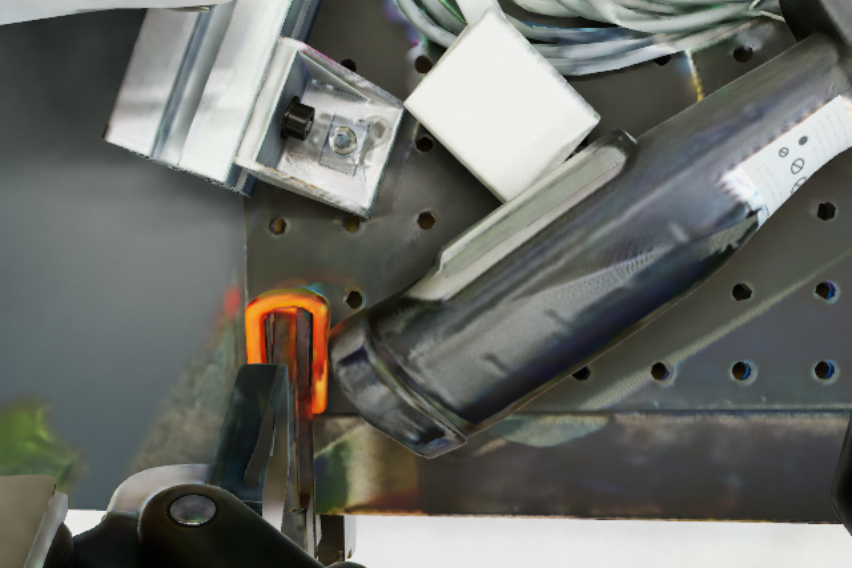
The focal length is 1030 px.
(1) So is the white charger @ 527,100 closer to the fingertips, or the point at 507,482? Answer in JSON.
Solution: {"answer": "white charger @ 527,100"}
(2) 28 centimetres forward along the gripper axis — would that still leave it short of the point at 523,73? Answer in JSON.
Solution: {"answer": false}
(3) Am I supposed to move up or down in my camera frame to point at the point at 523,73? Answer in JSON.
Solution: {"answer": "up"}
